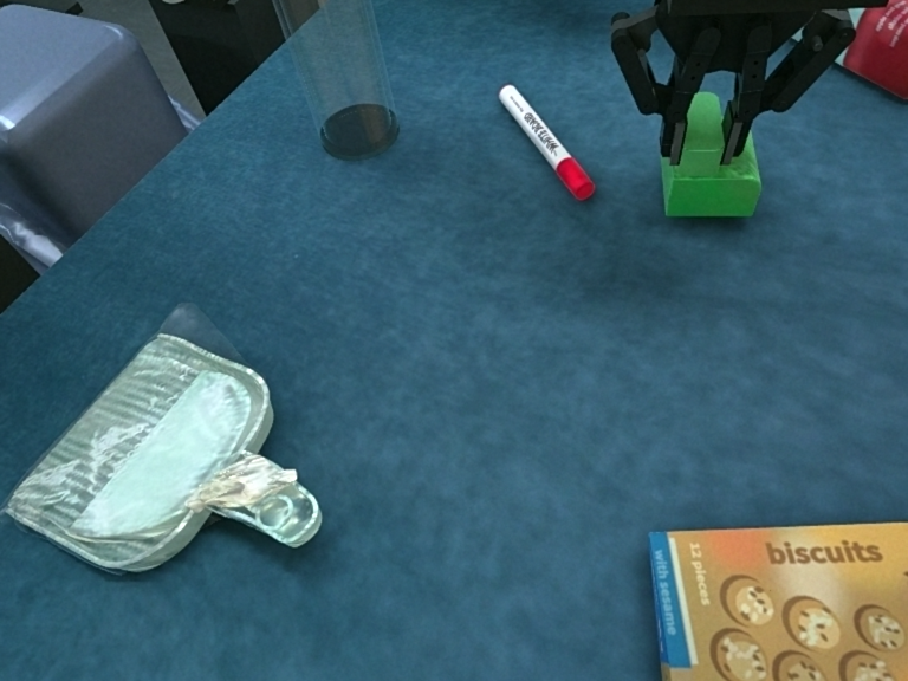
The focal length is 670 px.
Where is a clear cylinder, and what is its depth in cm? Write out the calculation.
Pixel: (317, 43)
Edges: (301, 85), (384, 58)
Size in pixels = √((384 − 301)² + (85 − 58)²) = 87 px
Actual size ≈ 6.8 cm
Depth = focal length × actual size / size in pixels = 670 × 6.8 / 87 = 52.4 cm
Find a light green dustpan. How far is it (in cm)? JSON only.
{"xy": [111, 468], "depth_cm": 40.5}
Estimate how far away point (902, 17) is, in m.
0.511
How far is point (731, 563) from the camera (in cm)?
33.4
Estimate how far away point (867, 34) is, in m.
0.536
